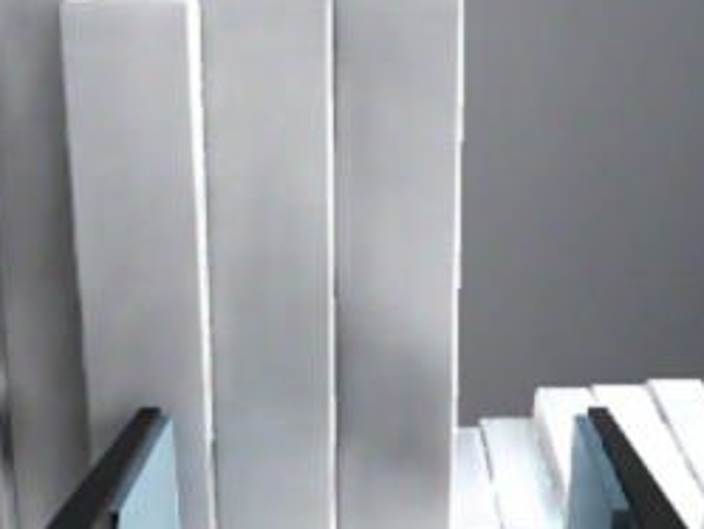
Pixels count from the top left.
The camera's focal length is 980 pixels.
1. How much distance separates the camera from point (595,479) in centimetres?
17.4 cm
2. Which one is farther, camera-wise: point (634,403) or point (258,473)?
point (634,403)
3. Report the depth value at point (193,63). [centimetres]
18.7 cm
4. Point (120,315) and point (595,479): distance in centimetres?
9.7 cm
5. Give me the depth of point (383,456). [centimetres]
20.7 cm
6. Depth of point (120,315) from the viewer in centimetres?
19.8 cm
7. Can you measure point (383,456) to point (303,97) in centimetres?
7.6 cm
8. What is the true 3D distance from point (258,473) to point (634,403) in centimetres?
28.6 cm
